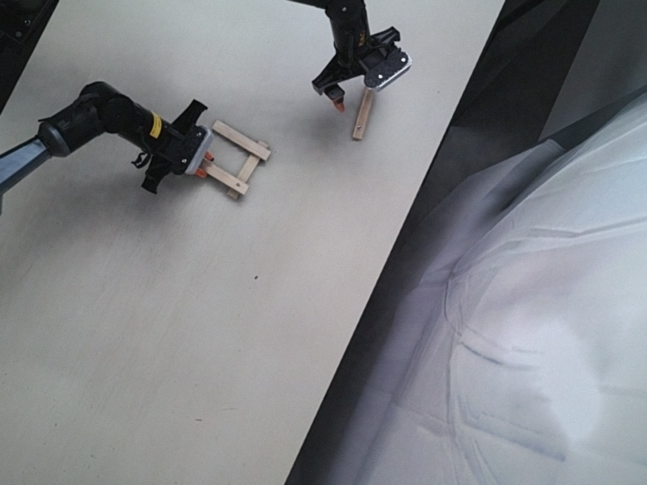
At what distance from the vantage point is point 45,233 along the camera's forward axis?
4.271ft

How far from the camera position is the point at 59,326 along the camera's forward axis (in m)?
1.30

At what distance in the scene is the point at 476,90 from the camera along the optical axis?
2057mm

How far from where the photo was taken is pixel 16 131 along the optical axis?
4.269 ft

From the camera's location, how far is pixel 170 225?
1330 millimetres

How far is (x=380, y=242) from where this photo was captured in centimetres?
137.7

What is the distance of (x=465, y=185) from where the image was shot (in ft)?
6.68

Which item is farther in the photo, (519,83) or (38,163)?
(519,83)

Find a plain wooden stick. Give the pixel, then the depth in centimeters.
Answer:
[263,154], 133.8 centimeters

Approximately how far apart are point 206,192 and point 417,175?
1.225 ft

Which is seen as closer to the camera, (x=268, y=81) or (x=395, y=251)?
(x=268, y=81)

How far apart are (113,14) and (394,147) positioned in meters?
0.54

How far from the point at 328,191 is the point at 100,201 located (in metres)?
0.39

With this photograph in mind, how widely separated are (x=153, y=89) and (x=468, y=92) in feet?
3.52

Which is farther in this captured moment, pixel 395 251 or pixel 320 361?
pixel 395 251

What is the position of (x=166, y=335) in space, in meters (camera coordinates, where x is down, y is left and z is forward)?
(0.158, 0.267, 1.322)

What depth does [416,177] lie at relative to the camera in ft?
4.56

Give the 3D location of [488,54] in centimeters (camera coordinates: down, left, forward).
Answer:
(-51.0, -44.9, 211.3)
